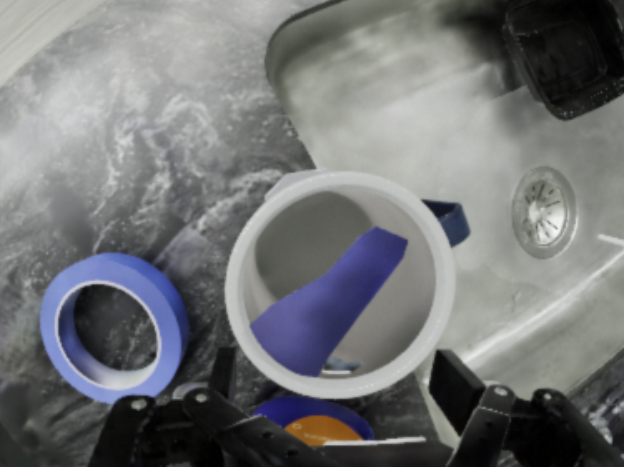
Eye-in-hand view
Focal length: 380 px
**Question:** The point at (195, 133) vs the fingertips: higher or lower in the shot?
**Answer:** higher

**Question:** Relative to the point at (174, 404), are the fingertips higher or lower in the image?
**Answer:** higher

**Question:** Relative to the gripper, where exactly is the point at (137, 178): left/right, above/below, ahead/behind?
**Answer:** 0.116 m left, 0.083 m up, 0.088 m forward

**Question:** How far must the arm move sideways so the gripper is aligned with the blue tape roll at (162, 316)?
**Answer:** 0.096 m left

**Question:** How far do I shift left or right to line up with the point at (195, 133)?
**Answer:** 0.076 m left

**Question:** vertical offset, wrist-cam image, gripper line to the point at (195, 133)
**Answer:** 0.110 m up

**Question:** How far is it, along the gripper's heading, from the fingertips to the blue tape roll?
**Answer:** 0.063 m

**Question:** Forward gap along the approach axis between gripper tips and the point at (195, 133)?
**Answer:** 0.088 m

